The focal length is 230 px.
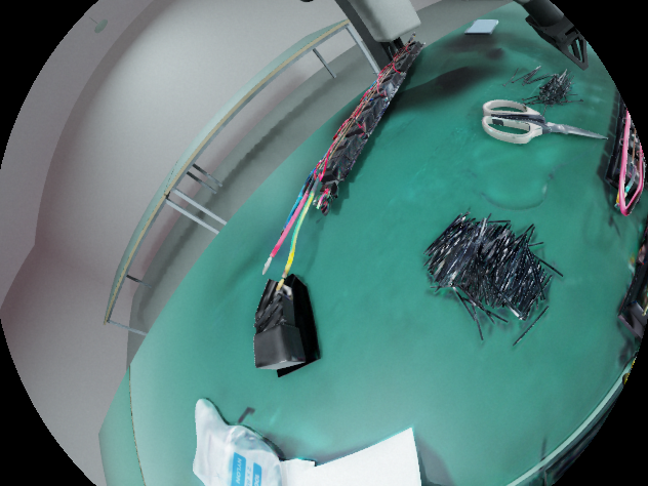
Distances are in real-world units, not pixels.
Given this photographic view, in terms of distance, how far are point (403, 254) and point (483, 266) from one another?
0.265ft

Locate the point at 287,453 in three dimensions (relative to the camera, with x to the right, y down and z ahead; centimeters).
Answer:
(-4.1, 23.5, 17.6)

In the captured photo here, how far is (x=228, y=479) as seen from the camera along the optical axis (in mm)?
166

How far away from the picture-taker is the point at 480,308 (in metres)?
0.15

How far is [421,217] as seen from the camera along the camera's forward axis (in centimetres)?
22.5

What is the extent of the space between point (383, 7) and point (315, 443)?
3.090 ft

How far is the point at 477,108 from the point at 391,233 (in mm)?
235

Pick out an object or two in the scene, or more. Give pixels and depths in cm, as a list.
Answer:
- plastic bag (227, 470): 17.6 cm
- mobile phone (470, 31): 31.8 cm
- scissors (528, 118): 17.1 cm
- black wiring assembly (294, 341): 22.2 cm

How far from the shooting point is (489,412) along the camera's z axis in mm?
109

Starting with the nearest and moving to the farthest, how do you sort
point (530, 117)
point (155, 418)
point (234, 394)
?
point (530, 117)
point (234, 394)
point (155, 418)

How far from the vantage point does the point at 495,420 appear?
0.10m

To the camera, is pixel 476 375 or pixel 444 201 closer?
pixel 476 375

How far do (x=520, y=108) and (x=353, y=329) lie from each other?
35.7 cm

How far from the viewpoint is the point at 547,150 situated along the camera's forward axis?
156mm

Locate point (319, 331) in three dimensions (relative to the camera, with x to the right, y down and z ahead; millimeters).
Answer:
(-5, 95, 234)

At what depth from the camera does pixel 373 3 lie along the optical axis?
386 mm

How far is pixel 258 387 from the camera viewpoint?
0.24 m

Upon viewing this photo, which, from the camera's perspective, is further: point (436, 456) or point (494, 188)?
point (494, 188)
